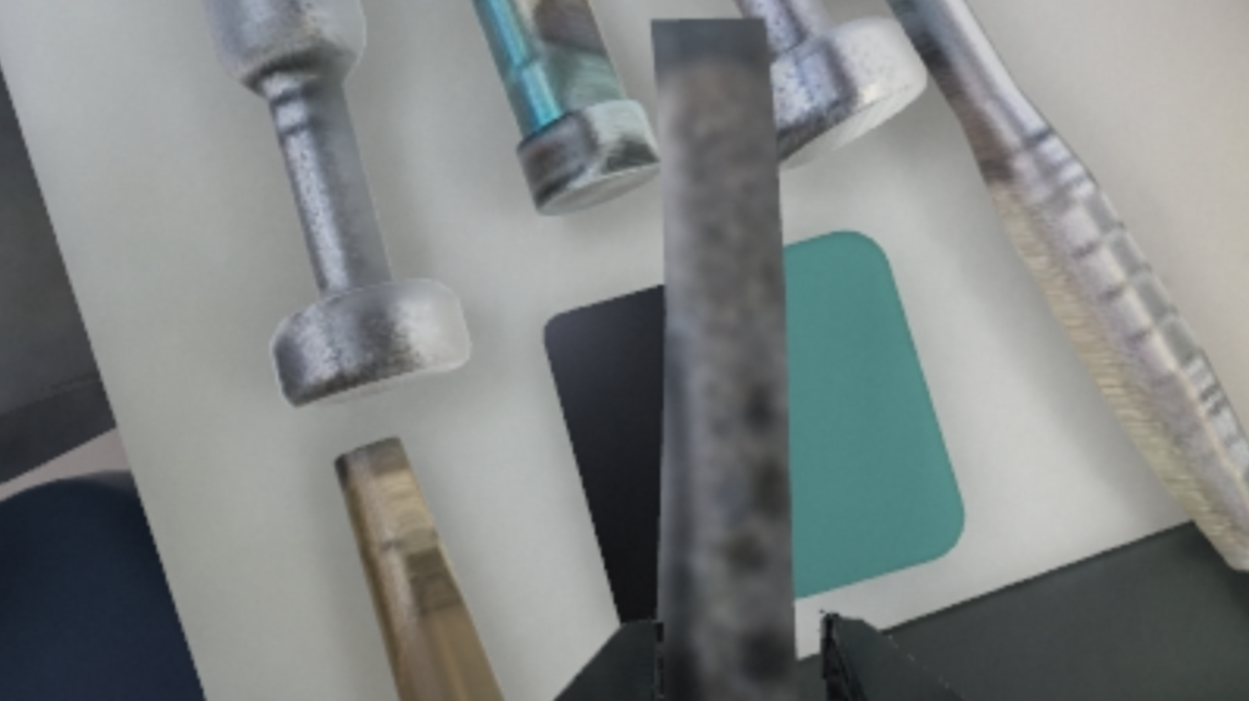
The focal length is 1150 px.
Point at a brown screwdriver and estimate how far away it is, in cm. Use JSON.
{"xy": [430, 621], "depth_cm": 14.3}
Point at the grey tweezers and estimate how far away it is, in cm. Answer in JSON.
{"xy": [702, 139], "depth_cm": 9.2}
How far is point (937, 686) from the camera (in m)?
0.075
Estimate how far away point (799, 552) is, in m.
0.149
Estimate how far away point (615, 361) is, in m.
0.154
